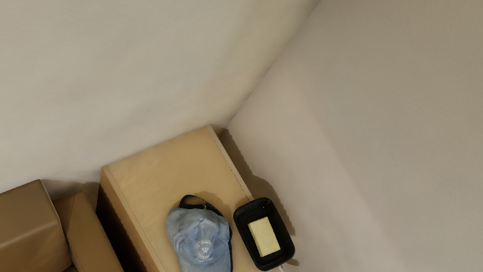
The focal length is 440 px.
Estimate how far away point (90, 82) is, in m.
0.84
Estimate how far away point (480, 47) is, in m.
0.75
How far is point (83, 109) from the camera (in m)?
0.93
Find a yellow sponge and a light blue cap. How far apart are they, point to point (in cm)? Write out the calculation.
Yellow sponge: at (263, 225), depth ≈ 144.1 cm
Light blue cap: at (200, 266), depth ≈ 131.7 cm
Gap in the image plane ≈ 22.7 cm
Depth gap = 144.1 - 131.7 = 12.4 cm
Straight-line distance = √(gap in the image plane² + depth gap²) = √(22.7² + 12.4²) = 25.9 cm
